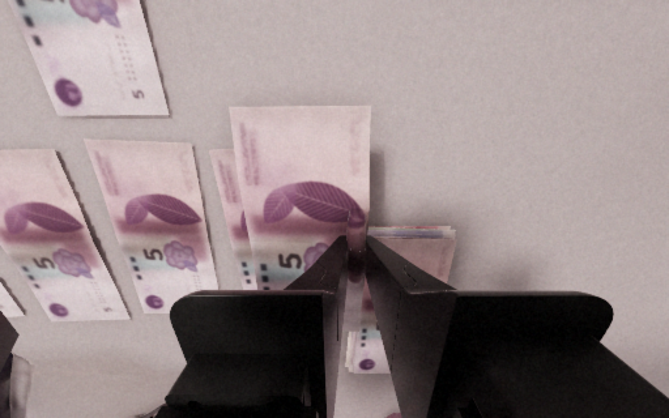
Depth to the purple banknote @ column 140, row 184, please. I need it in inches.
Roughly 5.3 inches.
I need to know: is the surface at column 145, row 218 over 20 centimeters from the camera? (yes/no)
No
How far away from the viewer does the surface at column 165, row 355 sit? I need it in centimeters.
Roughly 19.1 centimeters.
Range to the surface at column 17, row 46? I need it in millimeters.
111 millimeters.
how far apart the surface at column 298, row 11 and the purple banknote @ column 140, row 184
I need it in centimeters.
Close to 14.2 centimeters.
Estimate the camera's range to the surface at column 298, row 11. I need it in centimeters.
About 10.9 centimeters from the camera.
